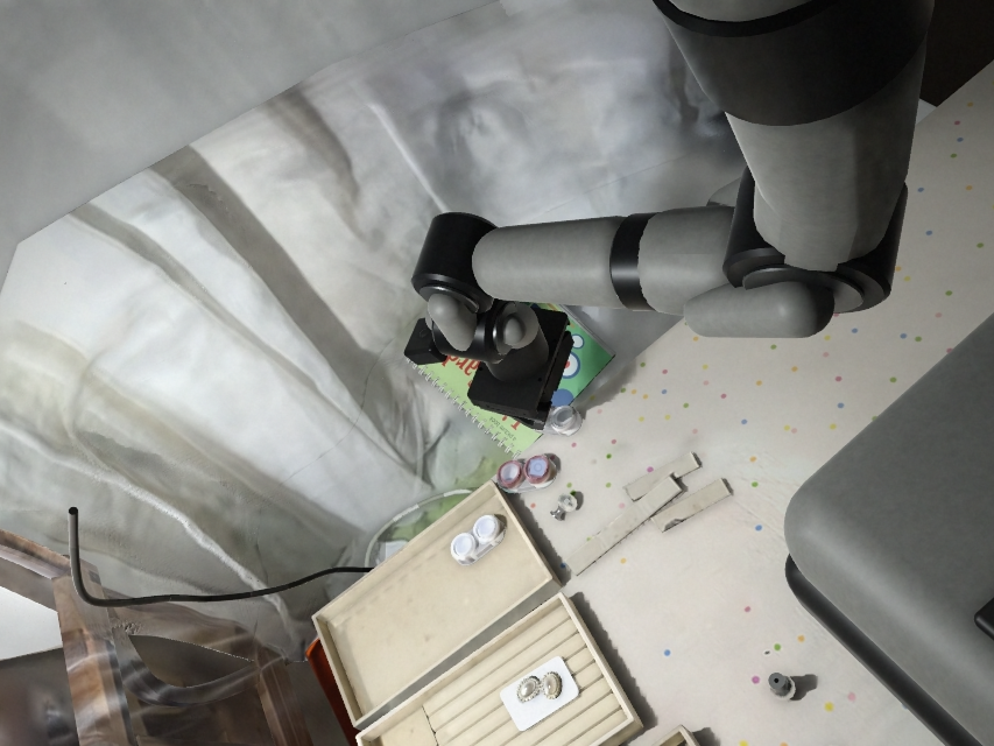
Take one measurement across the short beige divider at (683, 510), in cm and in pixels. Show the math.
Actual size ≈ 6.8 cm
Edges: (657, 525), (726, 486)
Size in the image = √((726 - 657)² + (525 - 486)²) = 79 px
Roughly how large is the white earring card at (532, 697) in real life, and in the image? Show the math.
Actual size ≈ 6.1 cm
Edges: (509, 712), (570, 674)
Size in the image = √((570 - 509)² + (712 - 674)²) = 72 px
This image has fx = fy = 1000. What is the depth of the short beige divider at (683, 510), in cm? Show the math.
Distance from the camera = focal length × actual size / size in the image = 1000 × 6.8 / 79 = 86.1 cm
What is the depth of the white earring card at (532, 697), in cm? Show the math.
Distance from the camera = focal length × actual size / size in the image = 1000 × 6.1 / 72 = 84.7 cm
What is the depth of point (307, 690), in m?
1.33
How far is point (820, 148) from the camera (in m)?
0.39
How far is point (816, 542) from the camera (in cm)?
60.5
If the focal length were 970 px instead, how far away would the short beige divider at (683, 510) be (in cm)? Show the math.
Distance from the camera = focal length × actual size / size in the image = 970 × 6.8 / 79 = 83.5 cm
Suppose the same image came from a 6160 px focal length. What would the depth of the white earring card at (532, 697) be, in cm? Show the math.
Distance from the camera = focal length × actual size / size in the image = 6160 × 6.1 / 72 = 521.9 cm
